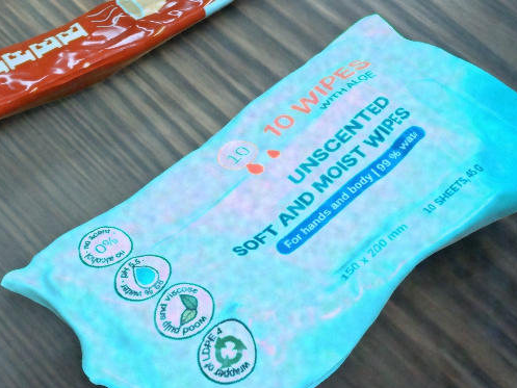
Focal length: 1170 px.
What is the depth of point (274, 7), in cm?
34.9
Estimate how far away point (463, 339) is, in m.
0.277
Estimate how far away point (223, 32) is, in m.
0.345
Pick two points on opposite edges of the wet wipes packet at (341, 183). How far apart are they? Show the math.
Real size ≈ 12.0 cm
Edges: (104, 384), (479, 68)
Apparent size = sqrt((479 - 104)^2 + (384 - 68)^2) = 490 px
